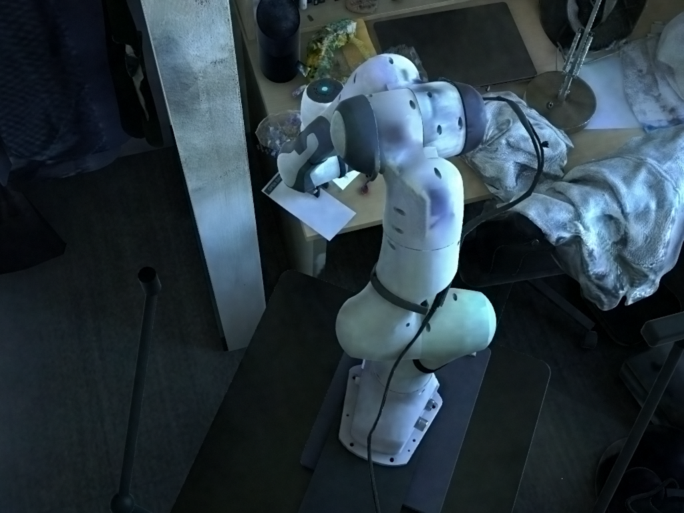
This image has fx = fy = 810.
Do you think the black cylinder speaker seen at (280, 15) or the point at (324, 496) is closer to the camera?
The point at (324, 496)
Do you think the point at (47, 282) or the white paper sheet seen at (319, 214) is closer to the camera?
The white paper sheet seen at (319, 214)
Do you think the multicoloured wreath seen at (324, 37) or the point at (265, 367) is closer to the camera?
The point at (265, 367)
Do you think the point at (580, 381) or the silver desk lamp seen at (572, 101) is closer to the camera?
The silver desk lamp seen at (572, 101)
